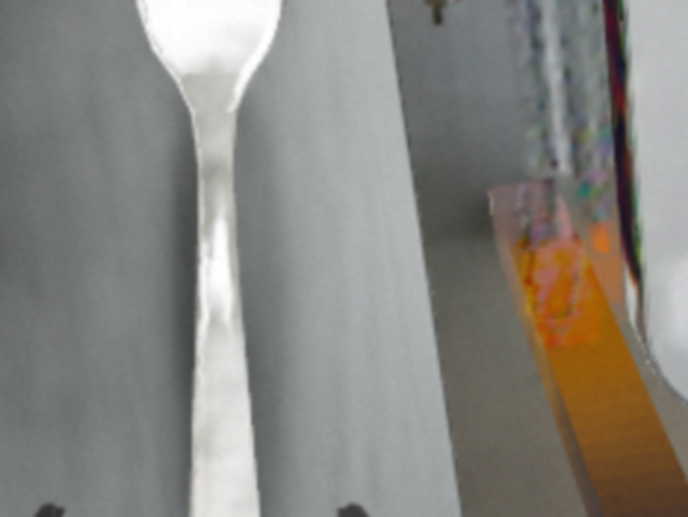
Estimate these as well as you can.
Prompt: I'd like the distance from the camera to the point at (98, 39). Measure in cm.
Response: Maybe 28.7 cm.

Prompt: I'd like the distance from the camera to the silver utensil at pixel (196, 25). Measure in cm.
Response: Maybe 28.4 cm.

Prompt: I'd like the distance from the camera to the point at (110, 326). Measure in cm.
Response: Maybe 30.9 cm.

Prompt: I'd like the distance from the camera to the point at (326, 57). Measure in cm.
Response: Maybe 29.0 cm.

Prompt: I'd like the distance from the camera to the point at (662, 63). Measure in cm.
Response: Maybe 28.3 cm.

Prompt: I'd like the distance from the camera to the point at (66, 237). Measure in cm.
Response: Maybe 30.1 cm.

